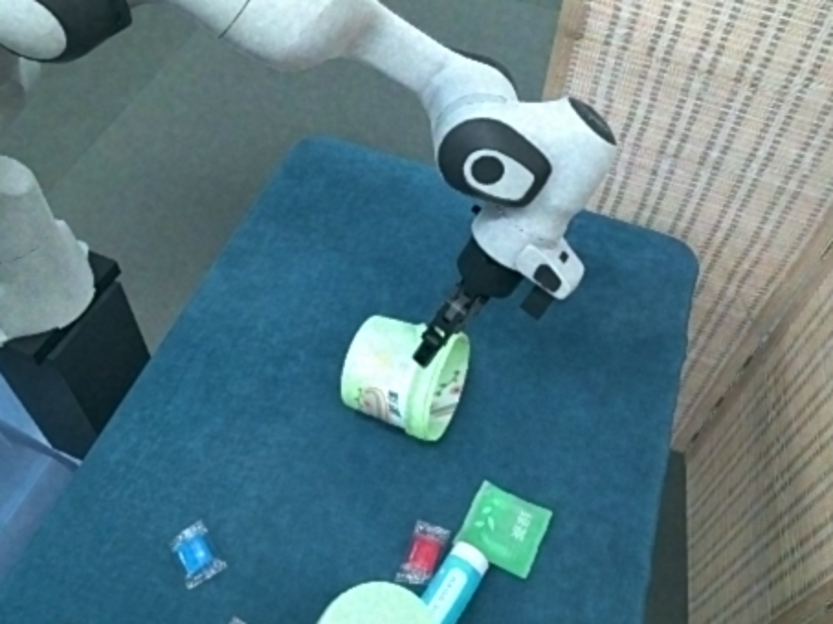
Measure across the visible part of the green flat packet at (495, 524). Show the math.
True span ~ 9.2 cm
Endpoints: (469, 512), (537, 545)
Apparent span = sqrt((537 - 469)**2 + (545 - 512)**2) = 76 px
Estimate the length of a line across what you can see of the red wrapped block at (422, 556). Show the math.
True span ~ 6.8 cm
Endpoints: (413, 583), (434, 526)
Apparent span = sqrt((434 - 413)**2 + (583 - 526)**2) = 61 px
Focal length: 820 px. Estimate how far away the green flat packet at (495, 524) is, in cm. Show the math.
Distance from the camera = focal length * true span / apparent span = 820 * 9.2 / 76 = 99.3 cm
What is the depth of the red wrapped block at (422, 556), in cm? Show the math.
Distance from the camera = focal length * true span / apparent span = 820 * 6.8 / 61 = 91.4 cm
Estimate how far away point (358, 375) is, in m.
1.014
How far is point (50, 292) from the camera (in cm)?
106.7
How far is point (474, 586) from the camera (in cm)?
93.3
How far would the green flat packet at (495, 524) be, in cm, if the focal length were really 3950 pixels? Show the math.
Distance from the camera = focal length * true span / apparent span = 3950 * 9.2 / 76 = 478.2 cm
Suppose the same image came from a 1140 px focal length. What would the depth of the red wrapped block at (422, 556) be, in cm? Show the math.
Distance from the camera = focal length * true span / apparent span = 1140 * 6.8 / 61 = 127.1 cm
